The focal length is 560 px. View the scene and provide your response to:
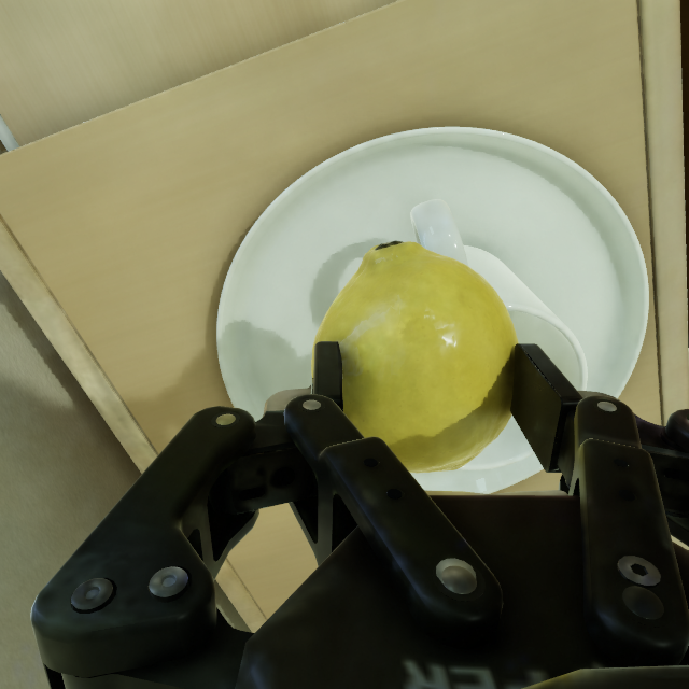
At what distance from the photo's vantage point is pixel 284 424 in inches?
4.87

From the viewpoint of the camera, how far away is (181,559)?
82 mm

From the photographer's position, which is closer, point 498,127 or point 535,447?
point 535,447

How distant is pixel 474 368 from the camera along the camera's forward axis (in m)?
0.156

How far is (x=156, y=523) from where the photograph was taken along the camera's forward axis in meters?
0.088

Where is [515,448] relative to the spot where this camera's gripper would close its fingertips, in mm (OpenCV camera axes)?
(61, 46, 104)

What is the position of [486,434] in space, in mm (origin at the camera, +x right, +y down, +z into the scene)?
(42, 27, 166)

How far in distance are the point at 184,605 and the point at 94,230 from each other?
29.5 cm

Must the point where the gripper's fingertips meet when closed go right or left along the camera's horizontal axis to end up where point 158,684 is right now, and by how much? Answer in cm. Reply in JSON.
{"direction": "left", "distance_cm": 4.9}

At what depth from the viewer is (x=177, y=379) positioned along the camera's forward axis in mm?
375

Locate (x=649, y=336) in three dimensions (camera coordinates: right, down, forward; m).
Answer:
(0.202, -0.005, 0.367)

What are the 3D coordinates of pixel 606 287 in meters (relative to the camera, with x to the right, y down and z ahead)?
(0.161, -0.035, 0.341)

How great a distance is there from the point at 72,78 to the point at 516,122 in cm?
25.0

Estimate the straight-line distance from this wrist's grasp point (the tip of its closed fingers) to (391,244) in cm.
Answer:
3.9

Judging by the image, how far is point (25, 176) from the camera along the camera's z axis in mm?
306

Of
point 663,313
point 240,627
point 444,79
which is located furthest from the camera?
point 240,627

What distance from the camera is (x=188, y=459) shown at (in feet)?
0.342

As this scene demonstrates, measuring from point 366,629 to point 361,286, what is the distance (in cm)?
11.3

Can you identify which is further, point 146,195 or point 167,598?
point 146,195

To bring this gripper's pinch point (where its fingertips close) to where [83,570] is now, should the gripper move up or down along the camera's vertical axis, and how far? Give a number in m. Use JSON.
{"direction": "down", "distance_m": 0.026}

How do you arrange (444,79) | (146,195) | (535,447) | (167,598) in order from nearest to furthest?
(167,598) → (535,447) → (444,79) → (146,195)

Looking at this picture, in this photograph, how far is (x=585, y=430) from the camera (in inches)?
4.58

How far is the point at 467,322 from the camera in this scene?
0.156m

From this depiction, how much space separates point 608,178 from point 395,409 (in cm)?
23.6

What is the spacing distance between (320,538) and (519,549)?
0.041 metres

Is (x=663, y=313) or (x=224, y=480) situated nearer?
(x=224, y=480)

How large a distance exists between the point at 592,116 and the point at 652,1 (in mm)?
55
